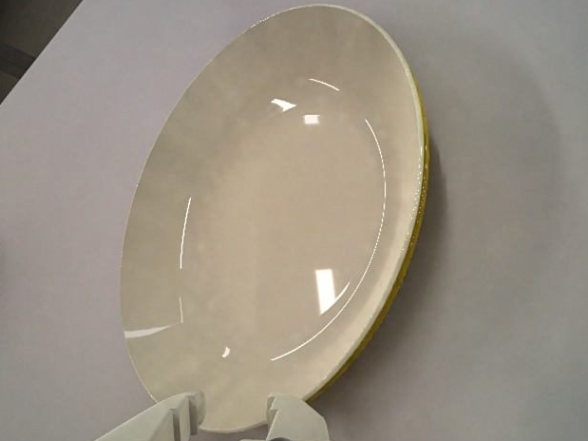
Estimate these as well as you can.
Prompt: What's the straight distance from the cream plate at pixel (256,203) over to the point at (305,171)?
Response: 36mm

Prompt: Work out how far the cream plate at pixel (256,203) is from the camera's viewpoint.
Response: 267mm

Prompt: Distance, the point at (378,381) to the point at (162,166)?
Response: 185mm

